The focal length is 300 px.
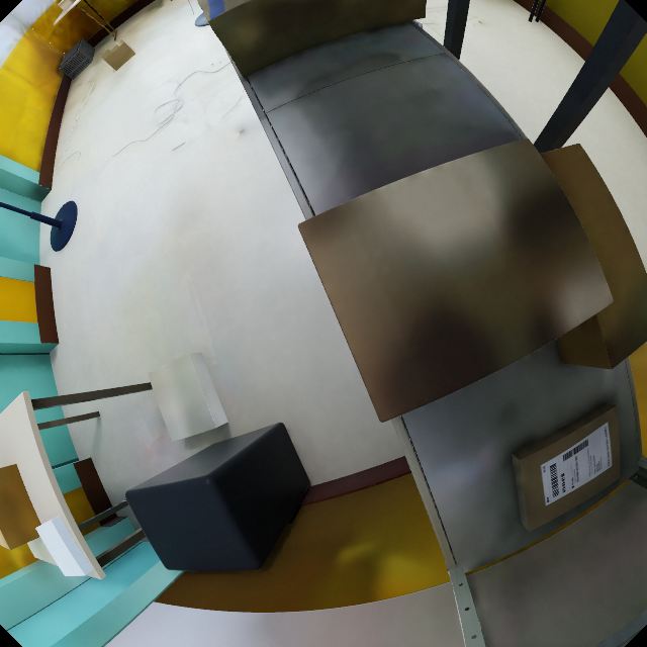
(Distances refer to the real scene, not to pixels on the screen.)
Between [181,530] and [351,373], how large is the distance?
2.548 ft

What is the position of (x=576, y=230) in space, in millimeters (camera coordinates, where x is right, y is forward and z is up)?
(231, 202, 84)

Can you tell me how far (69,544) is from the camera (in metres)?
0.483

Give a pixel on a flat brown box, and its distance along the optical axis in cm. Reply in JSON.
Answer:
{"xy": [565, 461], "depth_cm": 29.7}

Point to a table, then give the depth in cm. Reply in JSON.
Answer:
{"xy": [80, 398], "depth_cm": 79.9}

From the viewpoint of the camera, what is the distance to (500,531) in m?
0.335

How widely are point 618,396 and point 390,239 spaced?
456 mm

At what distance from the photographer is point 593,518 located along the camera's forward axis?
30.1cm

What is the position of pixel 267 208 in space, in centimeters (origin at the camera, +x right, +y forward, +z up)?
(-23.7, 121.1, 48.5)

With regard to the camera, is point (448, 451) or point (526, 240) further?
point (448, 451)

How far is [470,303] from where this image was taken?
220mm

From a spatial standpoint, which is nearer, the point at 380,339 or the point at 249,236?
the point at 380,339

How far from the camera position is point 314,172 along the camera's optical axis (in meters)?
0.420

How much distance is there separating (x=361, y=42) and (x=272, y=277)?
89.8 centimetres

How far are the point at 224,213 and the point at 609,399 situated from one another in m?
1.424

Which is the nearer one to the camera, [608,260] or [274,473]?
[608,260]

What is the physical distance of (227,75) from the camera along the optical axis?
4.359ft

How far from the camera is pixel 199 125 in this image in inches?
52.35

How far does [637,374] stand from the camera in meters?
0.583
